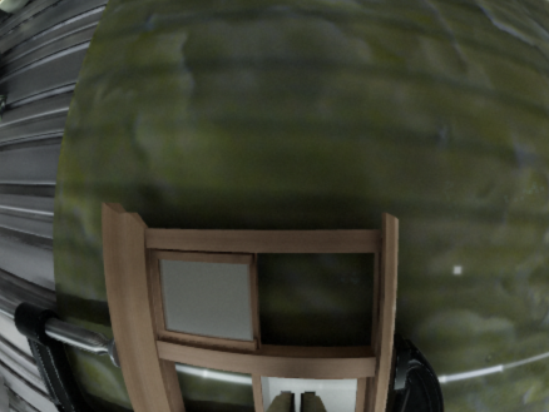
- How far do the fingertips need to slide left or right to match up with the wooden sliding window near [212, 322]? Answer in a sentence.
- My estimate is 4.4cm to the left.
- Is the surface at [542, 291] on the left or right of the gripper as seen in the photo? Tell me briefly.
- Going by the photo, right.
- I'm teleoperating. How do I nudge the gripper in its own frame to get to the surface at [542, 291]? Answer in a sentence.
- The fingertips will meet the surface at [542, 291] after a gripper-frame move of 17.0cm to the right, 3.3cm up and 3.4cm forward.
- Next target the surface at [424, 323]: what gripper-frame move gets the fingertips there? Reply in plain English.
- 7.1cm to the right, 2.5cm up and 3.3cm forward in the gripper frame.
